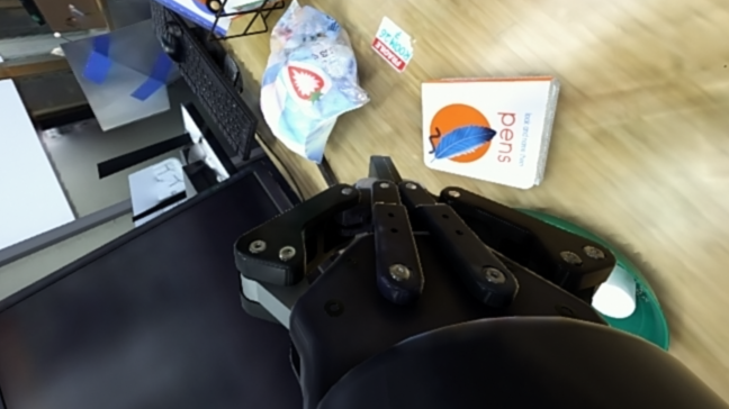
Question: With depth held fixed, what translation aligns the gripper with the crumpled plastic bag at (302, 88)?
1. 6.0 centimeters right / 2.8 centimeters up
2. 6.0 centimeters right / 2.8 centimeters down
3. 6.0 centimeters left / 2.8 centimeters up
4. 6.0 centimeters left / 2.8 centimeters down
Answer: 3

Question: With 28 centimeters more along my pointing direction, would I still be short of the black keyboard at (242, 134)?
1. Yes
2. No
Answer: 1

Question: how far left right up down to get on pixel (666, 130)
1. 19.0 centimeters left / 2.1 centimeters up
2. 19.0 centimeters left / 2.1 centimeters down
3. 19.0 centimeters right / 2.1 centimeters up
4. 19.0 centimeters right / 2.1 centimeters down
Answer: 3

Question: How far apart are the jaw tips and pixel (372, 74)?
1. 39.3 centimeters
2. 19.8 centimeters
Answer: 2

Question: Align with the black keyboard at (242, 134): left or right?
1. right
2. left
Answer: 2

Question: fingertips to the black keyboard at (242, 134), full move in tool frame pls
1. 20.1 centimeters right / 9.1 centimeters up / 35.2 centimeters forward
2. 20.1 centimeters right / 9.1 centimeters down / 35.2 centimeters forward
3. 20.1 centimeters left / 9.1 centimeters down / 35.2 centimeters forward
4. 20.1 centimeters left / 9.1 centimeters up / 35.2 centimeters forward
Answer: 3

